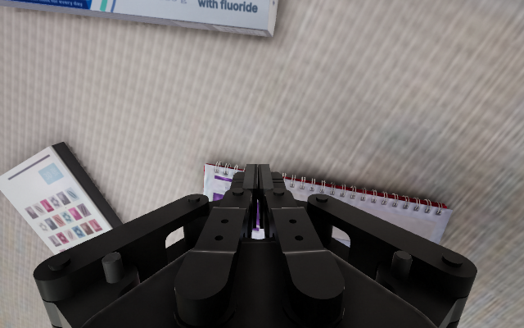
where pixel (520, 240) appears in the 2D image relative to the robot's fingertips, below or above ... below
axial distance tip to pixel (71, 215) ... 4in
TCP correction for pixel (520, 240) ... 8in right and 3in down
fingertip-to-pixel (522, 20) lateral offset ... 7in right
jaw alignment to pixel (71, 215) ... 8in left and 3in down
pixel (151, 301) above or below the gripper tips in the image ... below
